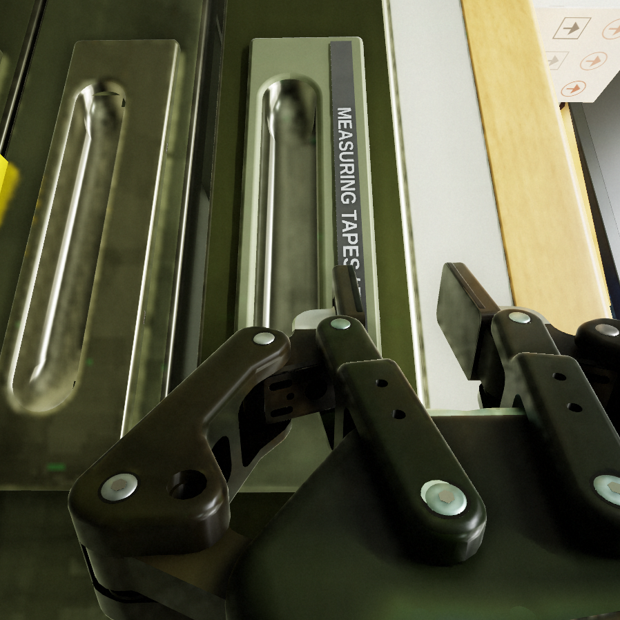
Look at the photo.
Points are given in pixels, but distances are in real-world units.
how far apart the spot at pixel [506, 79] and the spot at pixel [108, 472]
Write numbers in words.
twenty-four centimetres
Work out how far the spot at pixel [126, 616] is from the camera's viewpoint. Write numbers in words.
eight centimetres
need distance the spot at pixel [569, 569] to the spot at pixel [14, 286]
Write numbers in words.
twenty centimetres
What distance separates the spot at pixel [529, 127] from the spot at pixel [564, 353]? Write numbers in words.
fourteen centimetres
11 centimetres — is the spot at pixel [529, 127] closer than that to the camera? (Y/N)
N
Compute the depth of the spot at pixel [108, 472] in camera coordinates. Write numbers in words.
eight centimetres
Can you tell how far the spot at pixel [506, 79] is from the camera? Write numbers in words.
twenty-three centimetres
